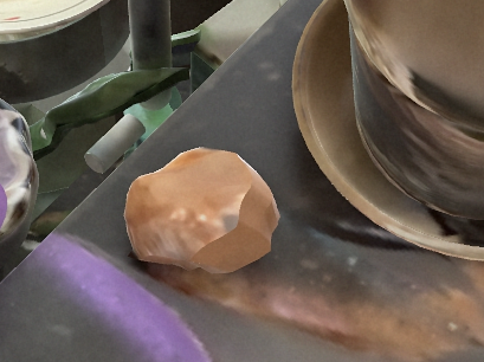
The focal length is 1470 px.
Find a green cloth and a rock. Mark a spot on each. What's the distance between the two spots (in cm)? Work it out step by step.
Green cloth: at (53, 129), depth ≈ 93.3 cm
Rock: at (179, 202), depth ≈ 72.8 cm
Difference in the image plane ≈ 10.1 cm
Depth difference = 93.3 - 72.8 = 20.5 cm
Total distance = √(difference in the image plane² + depth difference²) = √(10.1² + 20.5²) = 22.9 cm
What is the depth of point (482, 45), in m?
0.634
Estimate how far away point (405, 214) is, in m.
0.783
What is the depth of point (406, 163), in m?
0.755
